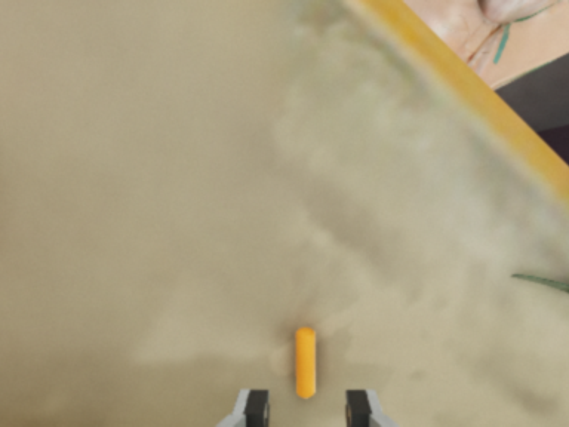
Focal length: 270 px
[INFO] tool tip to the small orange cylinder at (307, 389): 0.039 m
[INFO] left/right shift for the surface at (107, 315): 0.135 m left
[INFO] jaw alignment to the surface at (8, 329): 0.202 m left, 0.014 m up
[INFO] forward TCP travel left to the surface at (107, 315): 0.044 m
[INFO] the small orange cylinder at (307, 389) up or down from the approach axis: Down
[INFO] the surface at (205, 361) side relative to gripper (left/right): Left
